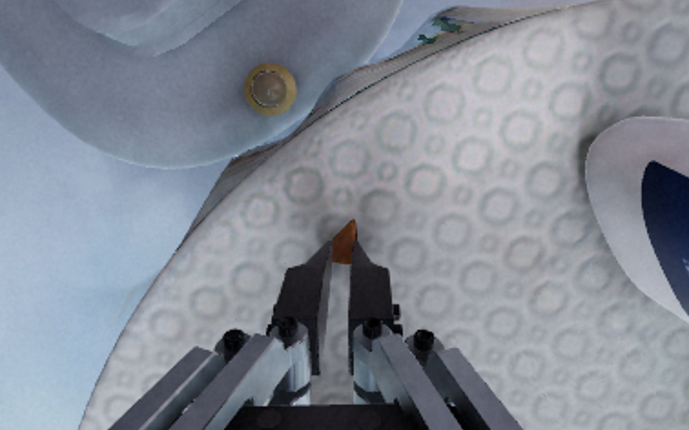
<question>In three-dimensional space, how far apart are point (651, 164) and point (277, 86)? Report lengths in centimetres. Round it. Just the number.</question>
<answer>44</answer>
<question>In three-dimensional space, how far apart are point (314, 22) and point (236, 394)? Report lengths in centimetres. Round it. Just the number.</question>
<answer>49</answer>
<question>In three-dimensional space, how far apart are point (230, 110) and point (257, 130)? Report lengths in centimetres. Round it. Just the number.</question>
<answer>4</answer>
